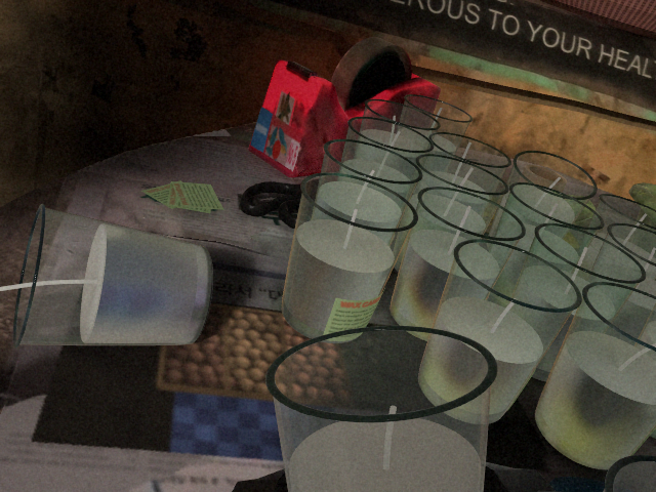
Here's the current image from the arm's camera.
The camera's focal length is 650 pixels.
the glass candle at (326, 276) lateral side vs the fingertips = left
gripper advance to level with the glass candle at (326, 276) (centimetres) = 13
